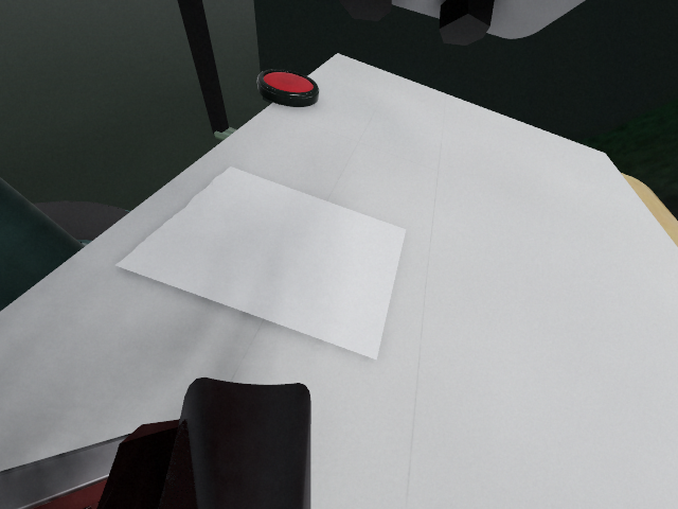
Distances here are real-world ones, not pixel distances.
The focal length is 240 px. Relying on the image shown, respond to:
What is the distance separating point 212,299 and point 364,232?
0.348ft

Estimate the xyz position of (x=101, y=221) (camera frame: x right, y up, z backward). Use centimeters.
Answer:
(-59.9, 8.3, -69.4)

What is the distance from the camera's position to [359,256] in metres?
0.17

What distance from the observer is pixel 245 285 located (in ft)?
0.48

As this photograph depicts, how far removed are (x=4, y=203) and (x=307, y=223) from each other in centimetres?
51.3

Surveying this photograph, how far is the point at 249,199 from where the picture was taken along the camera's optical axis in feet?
0.61

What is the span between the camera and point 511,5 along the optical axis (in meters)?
0.02

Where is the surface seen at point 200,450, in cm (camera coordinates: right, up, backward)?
(-0.8, -1.2, -1.6)

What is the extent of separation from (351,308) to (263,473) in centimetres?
13.1

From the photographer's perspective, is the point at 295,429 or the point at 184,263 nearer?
the point at 295,429

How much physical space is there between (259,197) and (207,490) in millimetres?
187

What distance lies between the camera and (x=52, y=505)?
41 millimetres

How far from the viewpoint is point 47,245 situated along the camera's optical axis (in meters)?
0.47

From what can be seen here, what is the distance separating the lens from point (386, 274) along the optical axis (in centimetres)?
16.4

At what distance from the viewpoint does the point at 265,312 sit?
0.449 ft

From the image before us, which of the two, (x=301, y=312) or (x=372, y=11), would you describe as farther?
(x=301, y=312)

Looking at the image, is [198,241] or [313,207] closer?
[198,241]
